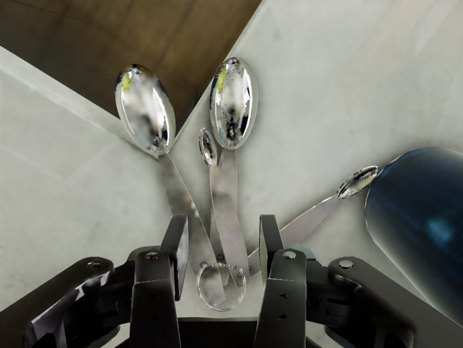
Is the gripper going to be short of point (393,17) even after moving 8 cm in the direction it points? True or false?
False.
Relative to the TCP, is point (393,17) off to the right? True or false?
True.
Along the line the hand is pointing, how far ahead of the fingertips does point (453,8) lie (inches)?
2.3 in.
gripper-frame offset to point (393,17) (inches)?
Right: 3.6 in, up: 3.9 in, forward: 2.3 in.
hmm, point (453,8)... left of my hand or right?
Right.
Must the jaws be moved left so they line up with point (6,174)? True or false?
True.
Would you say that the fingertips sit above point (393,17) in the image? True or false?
False.
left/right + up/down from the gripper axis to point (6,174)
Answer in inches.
Left: 4.9 in, up: 0.6 in.
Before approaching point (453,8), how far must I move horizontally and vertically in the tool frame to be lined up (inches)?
Right: 4.9 in, up: 4.1 in.
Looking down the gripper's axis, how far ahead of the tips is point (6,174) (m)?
0.045 m.
